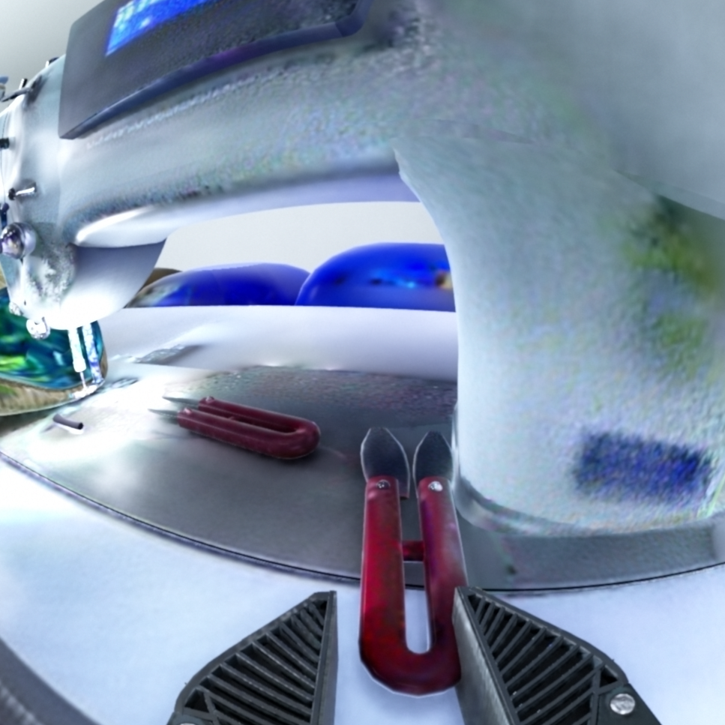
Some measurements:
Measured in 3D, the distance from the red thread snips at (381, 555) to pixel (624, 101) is 150 mm.
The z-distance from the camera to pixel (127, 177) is 112 mm.
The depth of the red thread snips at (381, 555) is 97 mm.
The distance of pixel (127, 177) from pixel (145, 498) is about 141 mm.
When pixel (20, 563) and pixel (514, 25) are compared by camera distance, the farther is pixel (20, 563).
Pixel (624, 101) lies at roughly 64 mm from the camera.
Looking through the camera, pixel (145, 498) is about 141 mm away.
